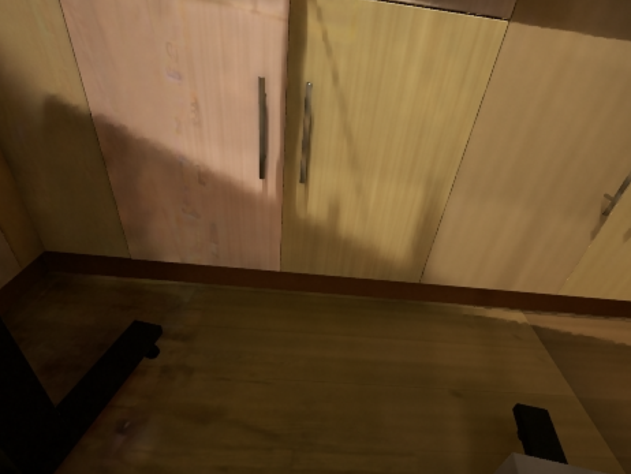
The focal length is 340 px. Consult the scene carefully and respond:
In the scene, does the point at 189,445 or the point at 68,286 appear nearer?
the point at 189,445

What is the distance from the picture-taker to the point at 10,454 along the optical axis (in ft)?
1.640

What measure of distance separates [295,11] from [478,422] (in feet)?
3.088

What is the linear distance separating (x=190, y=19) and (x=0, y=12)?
1.102ft

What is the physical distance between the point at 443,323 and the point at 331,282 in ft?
1.205

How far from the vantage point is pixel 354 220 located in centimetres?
86.6

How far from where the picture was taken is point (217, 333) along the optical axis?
918 millimetres

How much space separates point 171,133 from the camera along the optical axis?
769mm

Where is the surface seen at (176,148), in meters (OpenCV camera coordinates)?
(-0.300, -0.192, 0.786)

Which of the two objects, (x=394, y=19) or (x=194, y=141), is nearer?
(x=394, y=19)

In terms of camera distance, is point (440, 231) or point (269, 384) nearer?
point (269, 384)

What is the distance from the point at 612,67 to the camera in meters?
0.657

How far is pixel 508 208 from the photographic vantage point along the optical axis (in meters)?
0.830

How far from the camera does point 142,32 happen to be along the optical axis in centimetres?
67.2

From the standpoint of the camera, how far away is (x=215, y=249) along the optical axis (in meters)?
0.930

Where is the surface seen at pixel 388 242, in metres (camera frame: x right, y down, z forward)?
(0.200, 0.018, 0.898)

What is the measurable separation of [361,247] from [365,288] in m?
0.214

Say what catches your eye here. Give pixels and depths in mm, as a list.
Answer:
- door (202, 134): 767 mm
